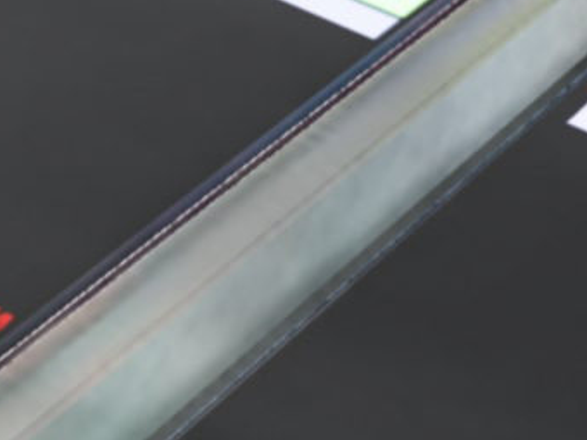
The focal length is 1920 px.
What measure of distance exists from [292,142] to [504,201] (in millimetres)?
31

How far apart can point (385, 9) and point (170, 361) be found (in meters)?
0.082

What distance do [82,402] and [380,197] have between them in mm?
58

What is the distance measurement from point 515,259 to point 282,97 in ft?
0.163

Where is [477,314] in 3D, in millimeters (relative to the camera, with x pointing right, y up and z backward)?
(24, -12, -248)

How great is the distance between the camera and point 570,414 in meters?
0.233

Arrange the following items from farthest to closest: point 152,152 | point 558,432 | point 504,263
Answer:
1. point 152,152
2. point 504,263
3. point 558,432

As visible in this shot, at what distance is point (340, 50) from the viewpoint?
293 millimetres

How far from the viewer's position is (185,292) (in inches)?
9.61

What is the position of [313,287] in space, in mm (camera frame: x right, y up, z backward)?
(3, -9, -265)

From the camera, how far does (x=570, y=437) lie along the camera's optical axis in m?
0.230

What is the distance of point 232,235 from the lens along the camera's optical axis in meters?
0.252

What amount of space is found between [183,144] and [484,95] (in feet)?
0.147

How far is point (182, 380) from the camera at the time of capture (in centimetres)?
24.9

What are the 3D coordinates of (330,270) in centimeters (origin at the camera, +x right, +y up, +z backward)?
(0.5, -0.7, -26.7)

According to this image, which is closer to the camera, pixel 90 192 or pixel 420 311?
pixel 420 311

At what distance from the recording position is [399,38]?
29.5 cm

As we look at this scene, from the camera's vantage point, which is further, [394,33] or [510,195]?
[394,33]

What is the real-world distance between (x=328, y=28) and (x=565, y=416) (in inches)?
3.50

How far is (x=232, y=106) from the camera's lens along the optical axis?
285 mm

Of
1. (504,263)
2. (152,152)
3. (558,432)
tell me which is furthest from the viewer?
(152,152)

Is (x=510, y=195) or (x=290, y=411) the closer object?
(x=290, y=411)

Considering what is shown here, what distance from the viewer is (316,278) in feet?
0.869
